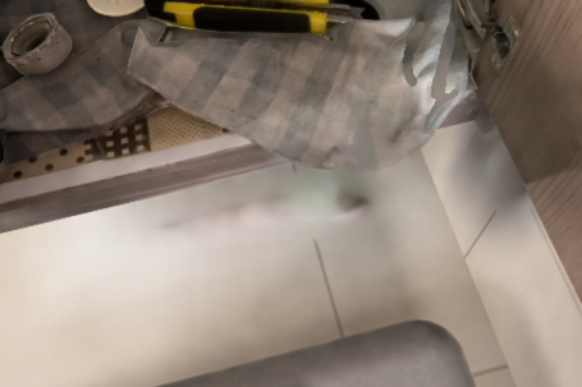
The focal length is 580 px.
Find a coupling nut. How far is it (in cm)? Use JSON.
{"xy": [40, 56], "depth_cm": 43.5}
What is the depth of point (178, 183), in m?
0.490
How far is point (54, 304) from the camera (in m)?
0.701
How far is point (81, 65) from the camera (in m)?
0.451
